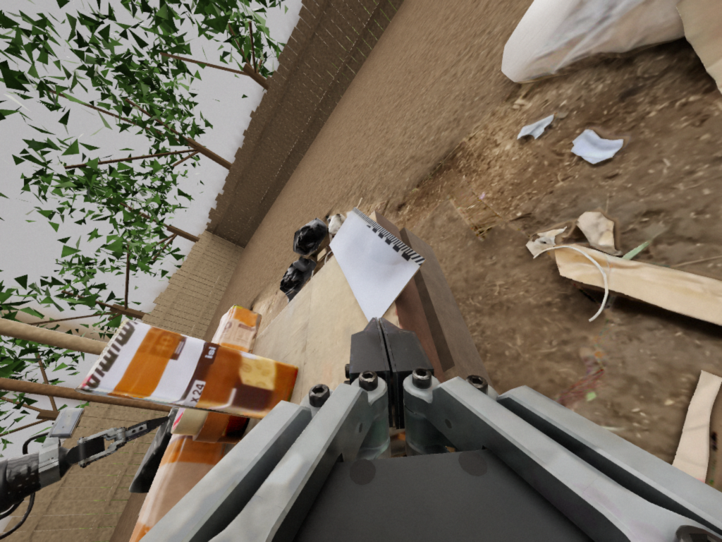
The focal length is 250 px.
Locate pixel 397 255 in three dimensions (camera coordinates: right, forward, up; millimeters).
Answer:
(57, 386, 24)

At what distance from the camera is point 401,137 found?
1282mm

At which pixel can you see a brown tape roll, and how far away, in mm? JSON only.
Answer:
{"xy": [235, 424], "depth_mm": 558}

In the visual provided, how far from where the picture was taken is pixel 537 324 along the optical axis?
461 mm

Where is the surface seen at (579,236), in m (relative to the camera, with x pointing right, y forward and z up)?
(0.428, 0.482, 0.067)

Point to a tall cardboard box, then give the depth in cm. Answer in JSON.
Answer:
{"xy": [219, 382], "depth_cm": 40.1}

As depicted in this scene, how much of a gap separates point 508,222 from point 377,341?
63.0 cm

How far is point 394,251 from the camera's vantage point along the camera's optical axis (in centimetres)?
39.7

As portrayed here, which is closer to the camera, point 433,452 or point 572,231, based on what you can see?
point 433,452

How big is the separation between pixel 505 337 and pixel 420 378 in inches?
19.74

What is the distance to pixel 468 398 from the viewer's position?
0.050m

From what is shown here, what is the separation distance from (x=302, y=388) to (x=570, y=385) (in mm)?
433

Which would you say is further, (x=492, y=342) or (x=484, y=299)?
(x=484, y=299)

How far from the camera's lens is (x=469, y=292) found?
58.6 centimetres

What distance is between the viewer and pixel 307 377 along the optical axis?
0.452 metres

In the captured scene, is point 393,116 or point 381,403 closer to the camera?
point 381,403

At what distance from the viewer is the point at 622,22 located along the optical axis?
501mm

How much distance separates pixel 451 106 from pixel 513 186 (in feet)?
1.935

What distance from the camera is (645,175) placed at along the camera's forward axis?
1.438 ft
